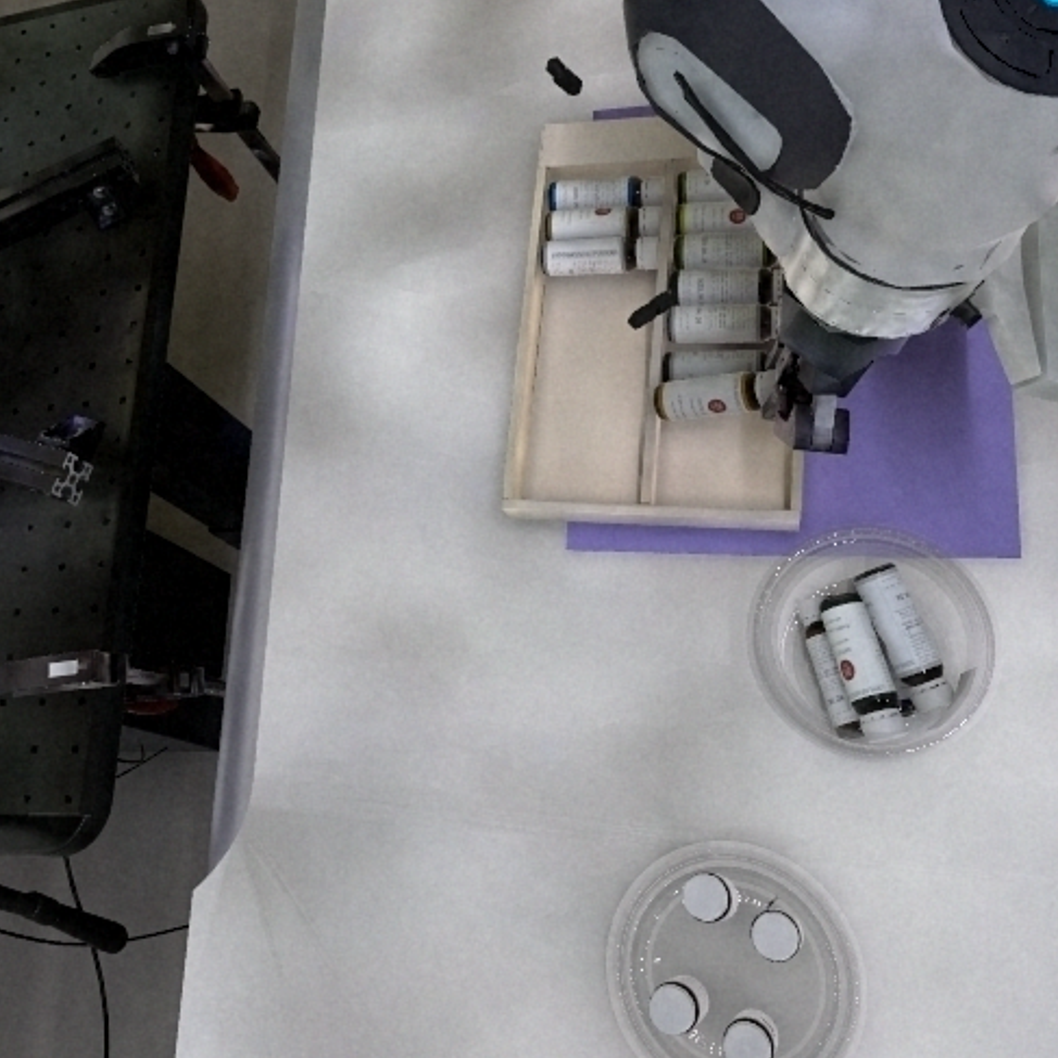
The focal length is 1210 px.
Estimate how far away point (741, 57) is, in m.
0.427
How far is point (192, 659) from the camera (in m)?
1.524
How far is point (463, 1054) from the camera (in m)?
0.682
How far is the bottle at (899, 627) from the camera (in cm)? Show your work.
Actual size ≈ 6.4 cm
Edge pixels: (872, 569), (925, 681)
Size in pixels = √((925 - 872)² + (681 - 569)²) = 124 px
Distance from the camera = focal length · actual size / size in pixels = 1210 · 6.4 / 124 = 62.5 cm
